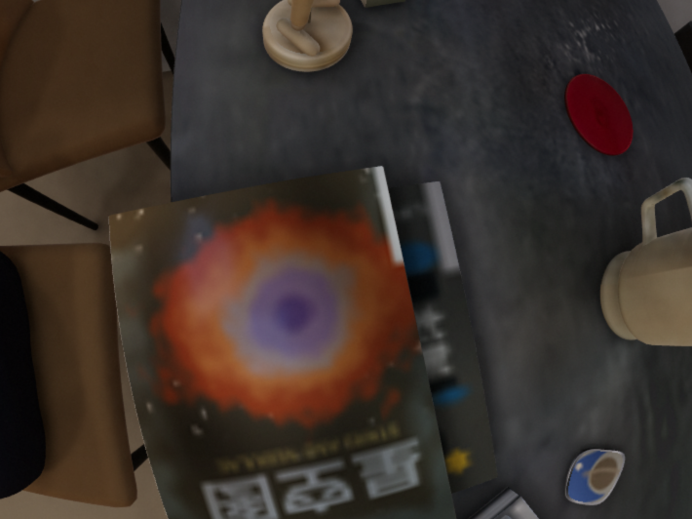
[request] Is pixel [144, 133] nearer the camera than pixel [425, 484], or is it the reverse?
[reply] Pixel [425, 484].
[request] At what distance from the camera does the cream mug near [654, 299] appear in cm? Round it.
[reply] 23 cm.
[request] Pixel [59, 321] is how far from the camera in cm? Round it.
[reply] 49 cm.
